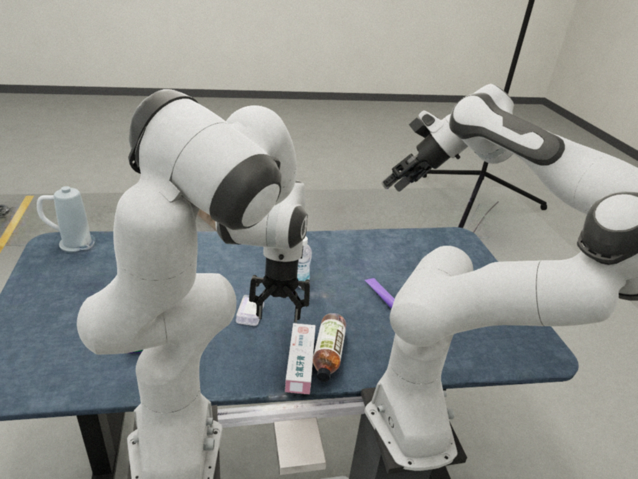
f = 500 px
(1) please estimate depth for the brown tea bottle at [322, 357]
Solution: approx. 118 cm
(2) Would you say the kettle at [66, 211] is behind the point at [490, 319], depth-wise, from the camera's view? Return a boolean.
Solution: true
(3) I need to know if the point at [304, 377] is closer than 230 cm to the camera. Return a boolean.
Solution: true
(4) I'd like the distance from the camera to the point at [87, 472].
Solution: approx. 173 cm
(5) The point at [547, 322] — depth?
Solution: approx. 81 cm
(6) If I'm looking through this camera, how far away is the point at [45, 327]?
Solution: approx. 127 cm
